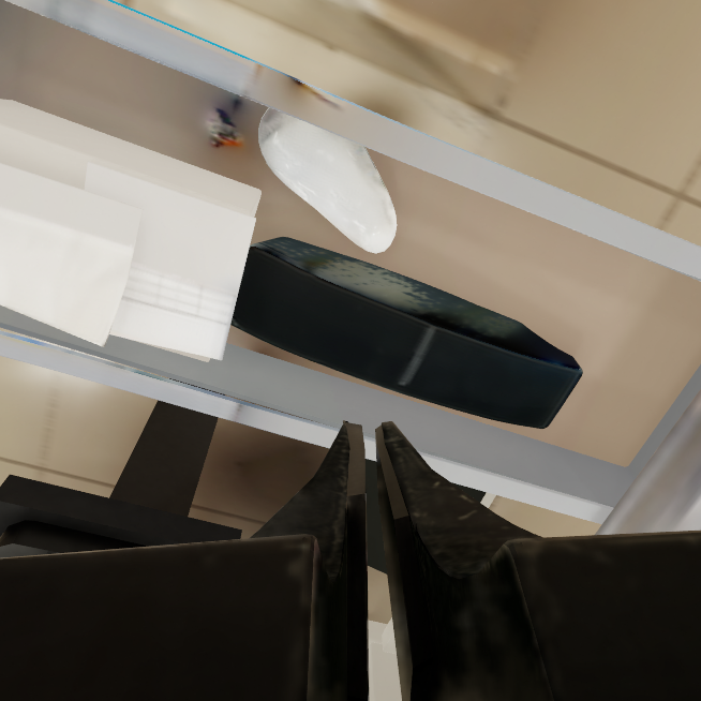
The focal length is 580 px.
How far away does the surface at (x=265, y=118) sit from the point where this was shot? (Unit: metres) 0.204
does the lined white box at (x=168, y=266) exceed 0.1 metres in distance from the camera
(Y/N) Y
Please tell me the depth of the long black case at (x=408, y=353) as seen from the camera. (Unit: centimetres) 23.5
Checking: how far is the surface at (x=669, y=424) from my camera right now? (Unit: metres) 0.275
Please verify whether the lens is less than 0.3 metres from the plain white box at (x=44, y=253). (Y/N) Y
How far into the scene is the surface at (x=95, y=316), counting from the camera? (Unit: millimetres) 199
